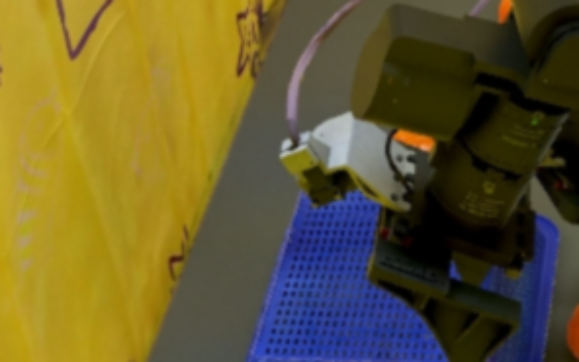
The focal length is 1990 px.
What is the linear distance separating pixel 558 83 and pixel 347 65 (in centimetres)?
97.5

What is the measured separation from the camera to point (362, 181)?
1.249m

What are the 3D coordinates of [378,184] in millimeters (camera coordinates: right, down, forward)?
(56, 2, 1255)

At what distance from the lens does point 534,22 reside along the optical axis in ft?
3.781

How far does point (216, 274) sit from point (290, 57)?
354 mm

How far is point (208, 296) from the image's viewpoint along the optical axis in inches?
73.52

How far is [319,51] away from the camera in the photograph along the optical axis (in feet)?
7.073

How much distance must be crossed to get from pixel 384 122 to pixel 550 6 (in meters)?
0.124

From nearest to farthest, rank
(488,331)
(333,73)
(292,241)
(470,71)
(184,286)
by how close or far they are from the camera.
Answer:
(470,71)
(488,331)
(292,241)
(184,286)
(333,73)

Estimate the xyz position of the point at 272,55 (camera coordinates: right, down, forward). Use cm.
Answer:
(-1.8, -13.6, 216.4)

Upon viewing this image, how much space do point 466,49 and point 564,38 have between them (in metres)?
0.063

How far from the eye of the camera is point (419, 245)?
1.263 meters

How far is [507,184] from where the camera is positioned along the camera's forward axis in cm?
123.1

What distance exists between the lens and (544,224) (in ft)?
6.140

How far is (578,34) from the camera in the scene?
1.141 meters

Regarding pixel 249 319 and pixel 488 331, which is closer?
pixel 488 331

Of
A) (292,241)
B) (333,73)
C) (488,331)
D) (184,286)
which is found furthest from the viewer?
(333,73)

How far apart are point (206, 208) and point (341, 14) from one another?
73.1 centimetres

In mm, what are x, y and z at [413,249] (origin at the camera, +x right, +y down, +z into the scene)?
(78, 43, 1259)

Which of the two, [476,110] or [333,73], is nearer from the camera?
[476,110]

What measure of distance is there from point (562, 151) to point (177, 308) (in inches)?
17.25

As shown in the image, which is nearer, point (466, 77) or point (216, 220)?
point (466, 77)

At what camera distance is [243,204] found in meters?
1.968
